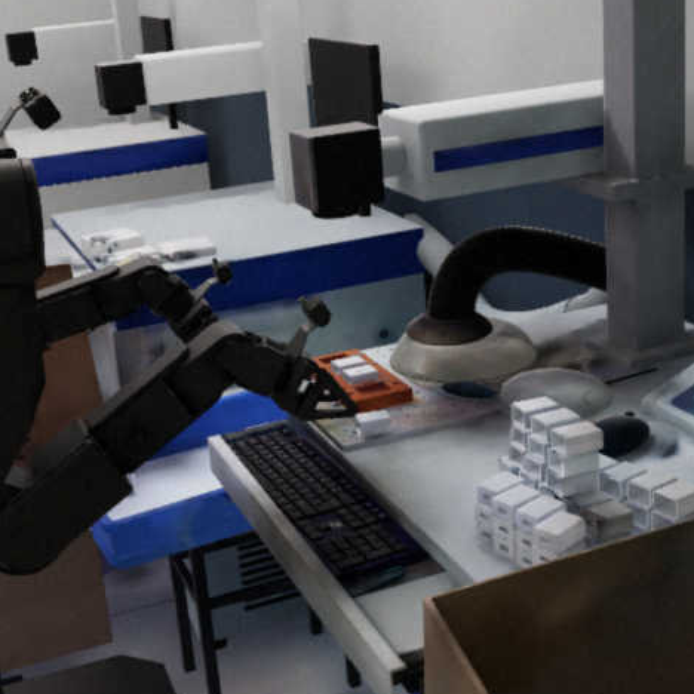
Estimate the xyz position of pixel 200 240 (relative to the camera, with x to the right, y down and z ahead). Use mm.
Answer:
(-345, -251, 2818)

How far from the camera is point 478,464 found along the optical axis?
1.57 m

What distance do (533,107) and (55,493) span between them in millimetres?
911

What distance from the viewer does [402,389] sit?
5.799ft

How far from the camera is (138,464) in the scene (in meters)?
1.44

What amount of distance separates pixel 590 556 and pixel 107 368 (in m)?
1.85

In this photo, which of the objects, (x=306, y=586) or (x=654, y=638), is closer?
(x=654, y=638)

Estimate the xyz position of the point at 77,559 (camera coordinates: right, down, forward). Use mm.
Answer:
(-563, 444, 2522)

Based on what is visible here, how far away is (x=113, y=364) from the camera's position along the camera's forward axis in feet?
8.95

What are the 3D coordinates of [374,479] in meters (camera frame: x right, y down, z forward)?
(0.035, 0.171, 1.557)

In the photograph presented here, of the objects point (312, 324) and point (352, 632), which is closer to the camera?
point (352, 632)

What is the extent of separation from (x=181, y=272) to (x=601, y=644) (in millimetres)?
1654

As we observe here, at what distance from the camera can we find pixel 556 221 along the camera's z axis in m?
2.43

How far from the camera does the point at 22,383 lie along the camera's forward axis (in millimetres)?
1341

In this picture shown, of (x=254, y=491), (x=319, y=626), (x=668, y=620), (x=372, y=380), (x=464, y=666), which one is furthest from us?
(x=319, y=626)

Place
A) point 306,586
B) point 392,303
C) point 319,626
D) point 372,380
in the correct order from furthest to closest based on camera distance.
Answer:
point 392,303 > point 319,626 > point 372,380 > point 306,586

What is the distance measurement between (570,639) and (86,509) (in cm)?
55.9

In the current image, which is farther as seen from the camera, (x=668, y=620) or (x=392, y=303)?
(x=392, y=303)

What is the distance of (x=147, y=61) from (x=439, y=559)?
2042 mm

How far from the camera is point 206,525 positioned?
6.574 feet

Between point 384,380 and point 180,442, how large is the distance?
2.281 ft

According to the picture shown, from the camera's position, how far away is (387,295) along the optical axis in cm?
289.3

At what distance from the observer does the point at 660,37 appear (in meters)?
1.74
